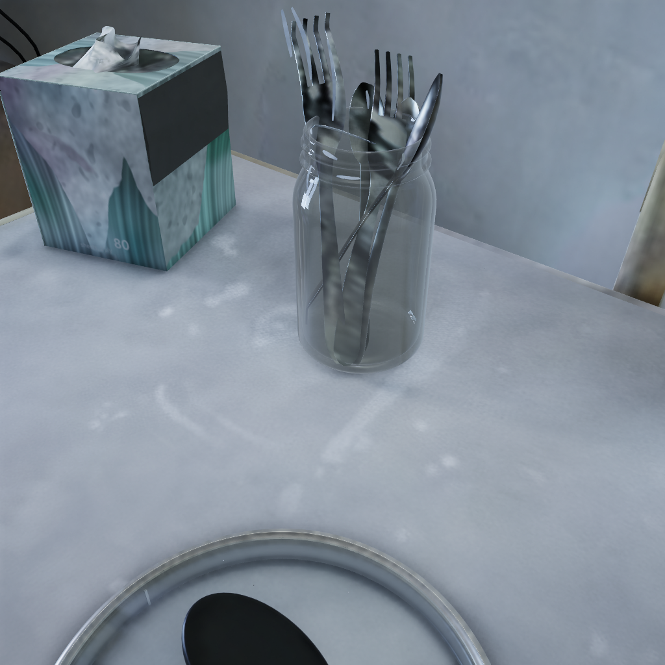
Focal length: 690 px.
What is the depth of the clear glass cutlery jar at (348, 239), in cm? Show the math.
Physical span ≈ 7.6 cm
Edges: (293, 234), (432, 247)
Span in the image = sqrt((432 - 293)^2 + (247 - 234)^2) = 140 px
Depth = focal length * physical span / span in the image = 690 * 7.6 / 140 = 37.5 cm
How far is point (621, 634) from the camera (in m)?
0.284
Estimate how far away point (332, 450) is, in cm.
36.5
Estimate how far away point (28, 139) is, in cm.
47.7
